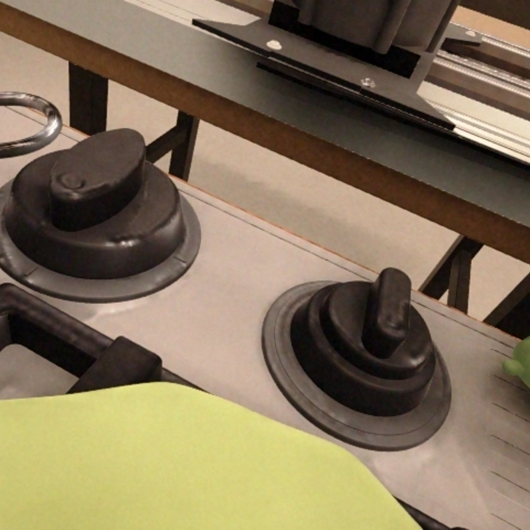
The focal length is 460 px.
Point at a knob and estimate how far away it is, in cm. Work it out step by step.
Pixel: (351, 349)
Edges: (342, 282), (386, 417)
Size in the image = sqrt((386 - 342)**2 + (417 - 282)**2) = 142 px
Actual size ~ 3.2 cm
Depth = focal length * actual size / size in the image = 460 * 3.2 / 142 = 10.4 cm
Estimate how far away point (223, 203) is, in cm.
15.1
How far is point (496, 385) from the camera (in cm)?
12.1
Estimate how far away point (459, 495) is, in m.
0.10
